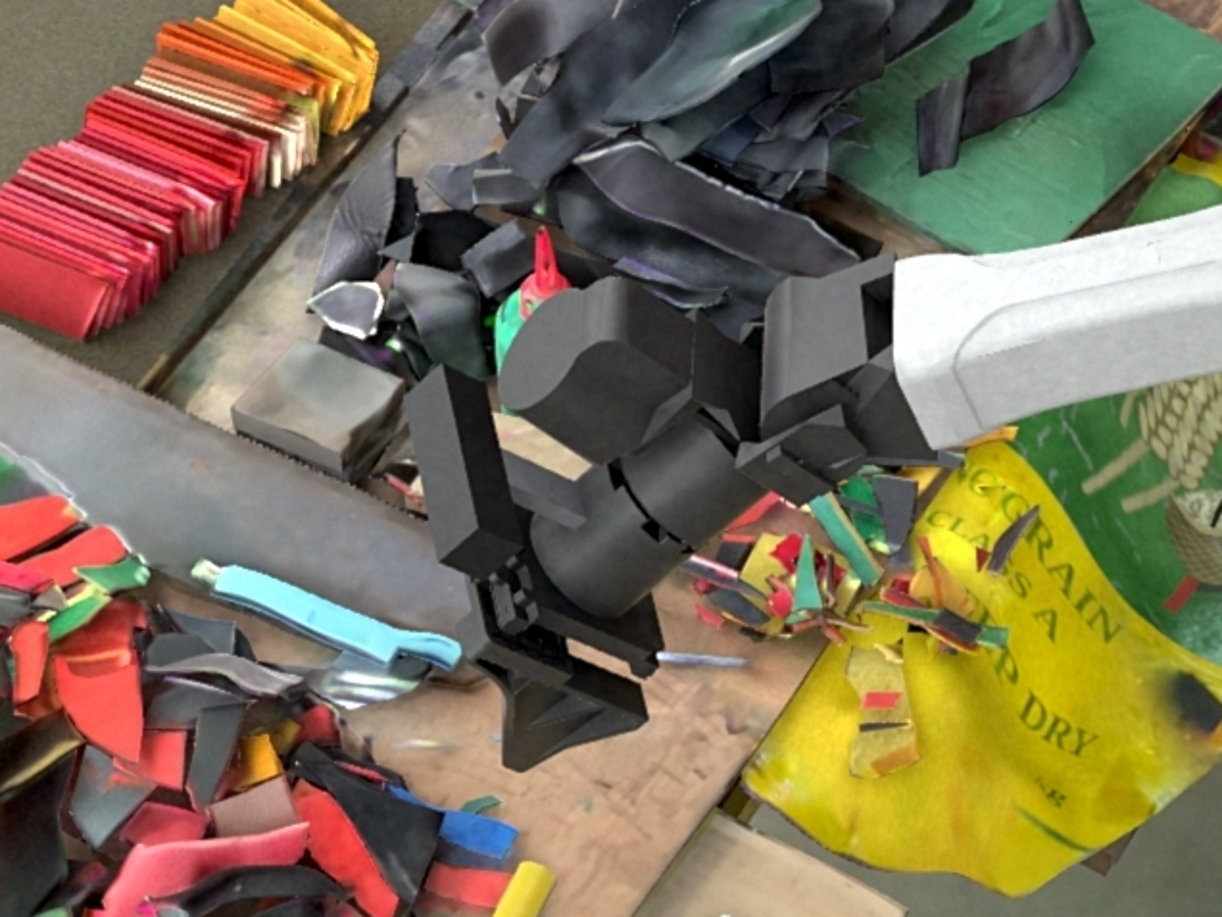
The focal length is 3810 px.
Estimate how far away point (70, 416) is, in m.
1.920
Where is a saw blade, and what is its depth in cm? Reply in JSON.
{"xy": [366, 543], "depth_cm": 187.4}
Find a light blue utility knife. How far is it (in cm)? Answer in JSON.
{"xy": [239, 581], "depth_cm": 184.4}
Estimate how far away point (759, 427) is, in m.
1.557
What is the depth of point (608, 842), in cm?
175.9
